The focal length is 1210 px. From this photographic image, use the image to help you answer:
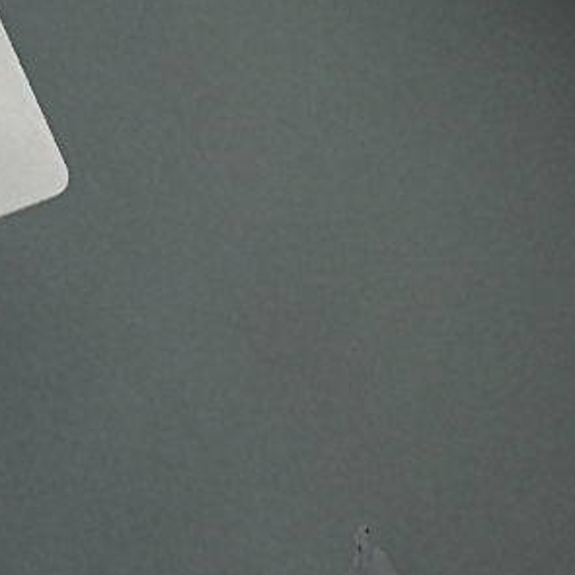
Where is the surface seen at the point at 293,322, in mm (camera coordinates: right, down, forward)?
(11, 75, 2648)

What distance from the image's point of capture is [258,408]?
2538 mm

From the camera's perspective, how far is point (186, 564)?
235.1 cm

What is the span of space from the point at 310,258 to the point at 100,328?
1.885ft

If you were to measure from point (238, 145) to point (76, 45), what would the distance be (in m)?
0.43

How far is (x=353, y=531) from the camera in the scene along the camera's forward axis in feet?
8.57

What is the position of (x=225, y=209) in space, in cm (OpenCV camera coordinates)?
(-13.5, -16.9, 260.7)

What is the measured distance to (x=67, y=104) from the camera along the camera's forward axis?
2.42 metres

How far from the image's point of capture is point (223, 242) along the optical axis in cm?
258.3

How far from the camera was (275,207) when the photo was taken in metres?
2.69

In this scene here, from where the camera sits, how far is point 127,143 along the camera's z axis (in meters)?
2.49

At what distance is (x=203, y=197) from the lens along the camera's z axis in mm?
2580

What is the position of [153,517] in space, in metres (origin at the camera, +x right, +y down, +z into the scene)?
(-0.258, 0.437, 2.330)

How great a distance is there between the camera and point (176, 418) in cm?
241.2
